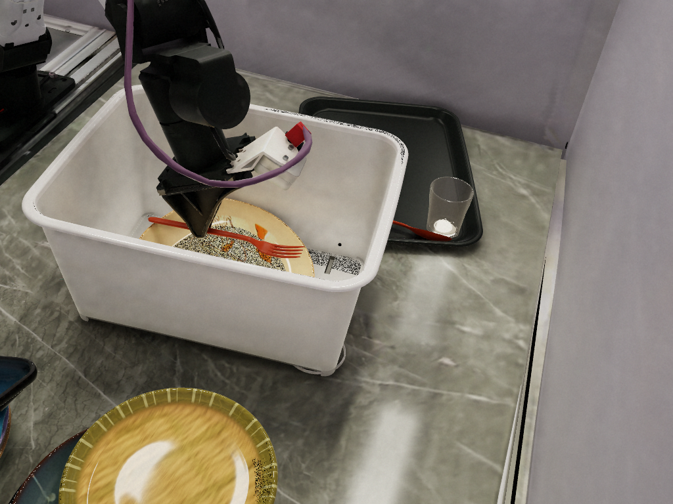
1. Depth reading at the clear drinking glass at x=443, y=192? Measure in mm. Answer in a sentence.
The clear drinking glass at x=443, y=192 has a depth from the camera of 1056 mm.
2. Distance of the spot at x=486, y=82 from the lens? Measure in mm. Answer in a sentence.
From the viewpoint of this photo, the spot at x=486, y=82 is 1254 mm away.
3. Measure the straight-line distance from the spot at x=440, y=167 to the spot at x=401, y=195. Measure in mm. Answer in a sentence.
The spot at x=440, y=167 and the spot at x=401, y=195 are 100 mm apart.
